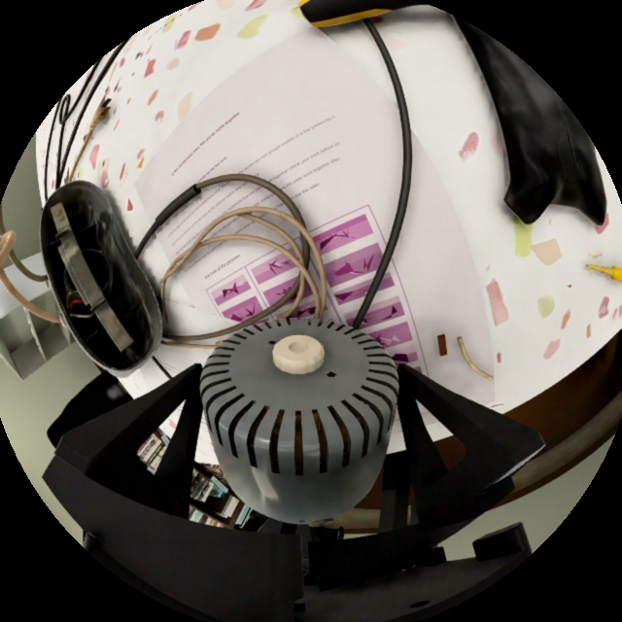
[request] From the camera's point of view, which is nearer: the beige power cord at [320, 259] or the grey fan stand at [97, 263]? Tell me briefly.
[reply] The beige power cord is nearer the lens.
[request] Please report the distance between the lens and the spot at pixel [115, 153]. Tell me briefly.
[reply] Close to 12.4 centimetres.
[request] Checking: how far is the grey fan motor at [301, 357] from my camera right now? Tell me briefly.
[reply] Approximately 8.5 centimetres.
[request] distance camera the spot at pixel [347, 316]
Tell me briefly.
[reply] The spot at pixel [347, 316] sits about 13.5 centimetres away.
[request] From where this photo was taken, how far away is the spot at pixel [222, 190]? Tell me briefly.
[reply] Approximately 12.1 centimetres.
